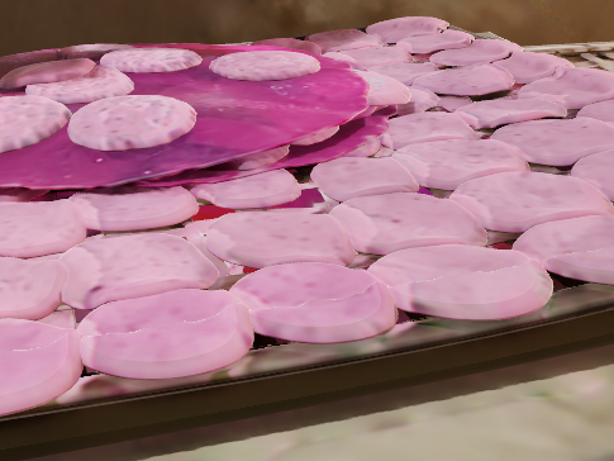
Which of the two, the spot at [504, 337] or the spot at [290, 138], is further from the camera?
spot at [290, 138]
Which of the two, the spot at [353, 150] or the spot at [598, 271], is further from the camera?
spot at [353, 150]
Which of the two, the spot at [357, 250] or the spot at [117, 104], is further from the camera?
spot at [117, 104]
